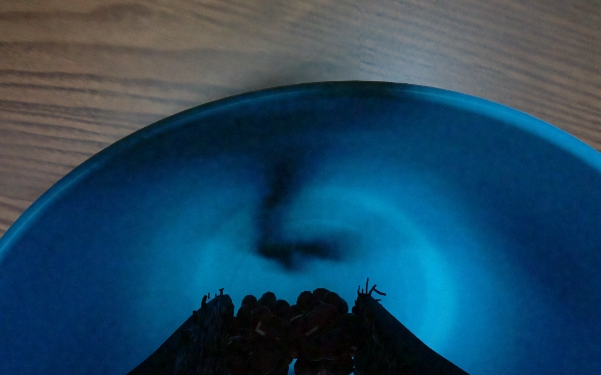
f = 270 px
> Depth of point 41,324 from the viewer in cm? Leave out the unit.
6.7
> Between point 600,24 and point 38,345, what's the distance in cm? Leave out the unit.
26.4
> Judging from the image, how far is point 438,237 from point 385,38 in cm? Leave out the unit.
10.2
> Relative to the camera, is point 406,310 nearer than point 38,345? (Y/N)
N
> Can you tell if point 438,237 is more than 20 centimetres away from the camera? (Y/N)
N
> For this image, determine the depth of point 385,38. (in cm) Leave out the unit.
14.0
> Depth of point 480,236 from the viewer in cm? Leave out the unit.
9.9
